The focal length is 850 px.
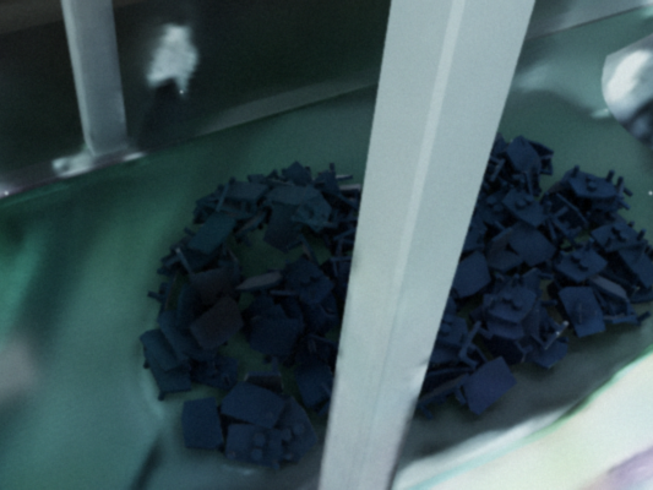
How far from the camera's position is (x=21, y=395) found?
77.5cm

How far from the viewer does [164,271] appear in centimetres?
84.7

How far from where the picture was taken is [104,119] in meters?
0.950

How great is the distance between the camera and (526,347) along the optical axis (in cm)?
81.9

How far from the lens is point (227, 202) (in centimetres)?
86.8

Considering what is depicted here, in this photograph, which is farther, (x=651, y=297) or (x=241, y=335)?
(x=651, y=297)

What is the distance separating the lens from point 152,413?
774 mm

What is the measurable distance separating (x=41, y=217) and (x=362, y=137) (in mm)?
393

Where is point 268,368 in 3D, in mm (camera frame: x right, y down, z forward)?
(-55, 118, 817)

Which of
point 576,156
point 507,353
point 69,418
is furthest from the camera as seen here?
point 576,156

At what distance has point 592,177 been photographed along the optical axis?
95.3 cm

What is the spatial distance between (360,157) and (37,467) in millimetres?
514

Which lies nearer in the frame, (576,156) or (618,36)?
(576,156)

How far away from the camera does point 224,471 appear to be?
74.2 centimetres

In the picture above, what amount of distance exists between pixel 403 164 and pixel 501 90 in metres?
0.057

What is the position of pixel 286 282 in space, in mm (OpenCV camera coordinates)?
(-38, 36, 809)

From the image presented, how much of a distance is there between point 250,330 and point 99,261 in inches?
7.37
